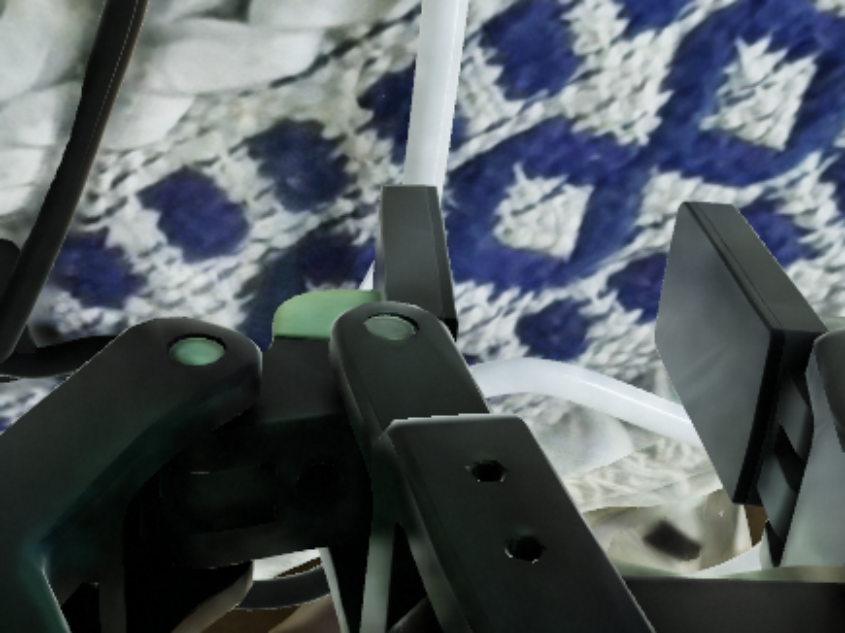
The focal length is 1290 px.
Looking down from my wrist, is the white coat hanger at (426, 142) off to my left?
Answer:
Yes.
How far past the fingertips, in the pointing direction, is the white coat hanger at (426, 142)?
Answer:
~3.9 cm.
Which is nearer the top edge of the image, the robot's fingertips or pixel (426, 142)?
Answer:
Pixel (426, 142).
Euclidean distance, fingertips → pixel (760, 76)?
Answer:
~7.7 cm.
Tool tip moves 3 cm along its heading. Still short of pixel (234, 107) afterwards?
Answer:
Yes.
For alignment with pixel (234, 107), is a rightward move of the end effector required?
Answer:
No.
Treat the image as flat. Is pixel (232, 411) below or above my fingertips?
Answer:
Below.
